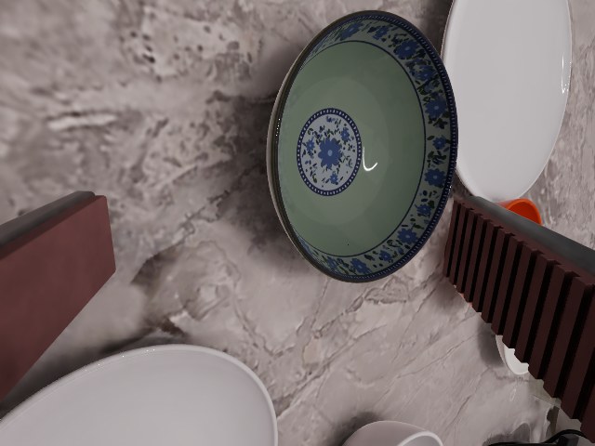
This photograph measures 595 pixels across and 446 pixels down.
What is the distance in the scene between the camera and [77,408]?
194 mm

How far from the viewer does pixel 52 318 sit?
0.069 meters

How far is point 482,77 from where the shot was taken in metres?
0.363

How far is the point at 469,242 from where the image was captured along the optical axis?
0.285 ft

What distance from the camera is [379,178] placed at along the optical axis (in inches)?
11.38

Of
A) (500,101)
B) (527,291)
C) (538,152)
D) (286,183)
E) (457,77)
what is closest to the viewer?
(527,291)

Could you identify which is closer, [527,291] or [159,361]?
[527,291]

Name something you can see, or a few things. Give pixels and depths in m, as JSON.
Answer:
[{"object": "green bowl", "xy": [386, 149], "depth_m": 0.287}]

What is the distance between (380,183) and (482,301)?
0.212 meters

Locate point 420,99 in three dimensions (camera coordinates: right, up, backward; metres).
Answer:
(0.083, 0.083, -0.270)

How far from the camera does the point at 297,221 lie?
23.8 cm

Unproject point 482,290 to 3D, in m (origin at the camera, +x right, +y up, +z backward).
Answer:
(0.038, -0.014, -0.081)

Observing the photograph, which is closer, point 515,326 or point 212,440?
point 515,326

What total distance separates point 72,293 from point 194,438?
203 millimetres

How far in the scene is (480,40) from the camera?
1.149 feet

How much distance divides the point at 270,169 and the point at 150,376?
128mm

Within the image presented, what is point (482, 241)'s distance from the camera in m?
0.082
